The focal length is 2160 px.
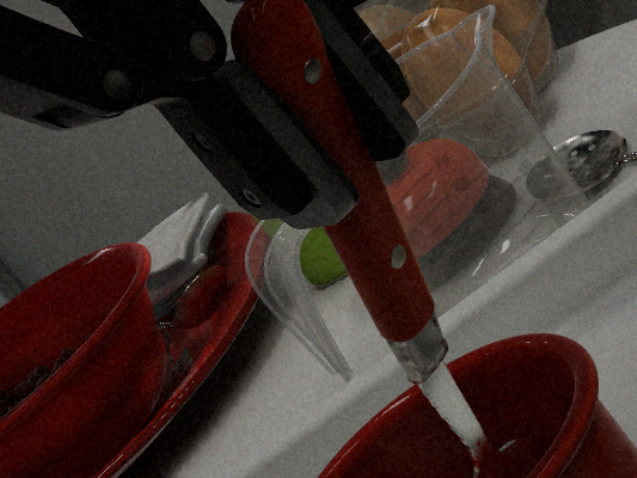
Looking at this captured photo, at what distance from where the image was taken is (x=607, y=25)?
174.4cm

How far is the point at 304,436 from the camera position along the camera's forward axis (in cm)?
74.2

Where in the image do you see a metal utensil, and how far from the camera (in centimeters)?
(605,158), 82.9 centimeters

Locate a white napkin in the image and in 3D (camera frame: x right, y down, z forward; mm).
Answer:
[172, 256], at (-66, 8, 972)

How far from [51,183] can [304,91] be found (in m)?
1.410

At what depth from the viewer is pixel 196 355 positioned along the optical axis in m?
0.964

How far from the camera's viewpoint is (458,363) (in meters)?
0.552

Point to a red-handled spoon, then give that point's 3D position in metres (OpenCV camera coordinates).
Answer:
(259, 40), at (-0.011, -0.037, 0.400)

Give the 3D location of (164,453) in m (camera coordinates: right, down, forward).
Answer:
(-0.064, 0.090, 0.902)

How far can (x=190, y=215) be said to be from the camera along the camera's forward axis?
3.295 ft

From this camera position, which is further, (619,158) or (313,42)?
(619,158)

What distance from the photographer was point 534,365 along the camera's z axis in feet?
1.760

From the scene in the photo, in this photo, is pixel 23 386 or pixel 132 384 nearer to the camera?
pixel 132 384

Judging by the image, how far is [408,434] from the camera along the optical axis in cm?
55.7

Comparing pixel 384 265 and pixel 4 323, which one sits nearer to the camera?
pixel 384 265

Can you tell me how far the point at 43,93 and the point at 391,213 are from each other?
0.086 meters

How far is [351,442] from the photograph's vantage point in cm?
55.4

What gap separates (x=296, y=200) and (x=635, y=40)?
0.526 m

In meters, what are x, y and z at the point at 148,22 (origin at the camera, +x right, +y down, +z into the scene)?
(-0.031, -0.039, 0.393)

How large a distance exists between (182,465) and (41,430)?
59 mm
